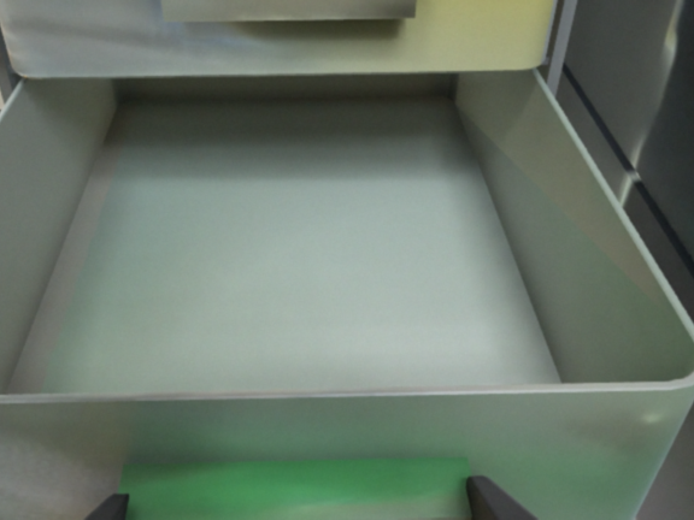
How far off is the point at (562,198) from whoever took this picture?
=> approximately 168 mm
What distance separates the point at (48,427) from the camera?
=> approximately 104 mm
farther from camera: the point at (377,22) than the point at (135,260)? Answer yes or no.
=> no
